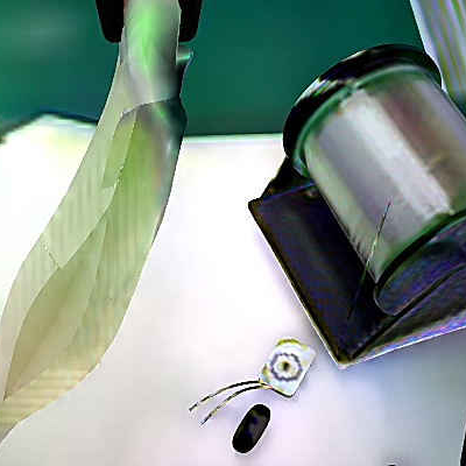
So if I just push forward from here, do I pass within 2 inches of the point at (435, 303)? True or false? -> false
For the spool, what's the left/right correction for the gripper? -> right by 4 inches
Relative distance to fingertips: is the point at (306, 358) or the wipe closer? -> the wipe
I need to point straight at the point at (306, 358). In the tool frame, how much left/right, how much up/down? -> right by 3 inches, down by 5 inches
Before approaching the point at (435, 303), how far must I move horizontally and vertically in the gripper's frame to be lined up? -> right by 5 inches, down by 4 inches
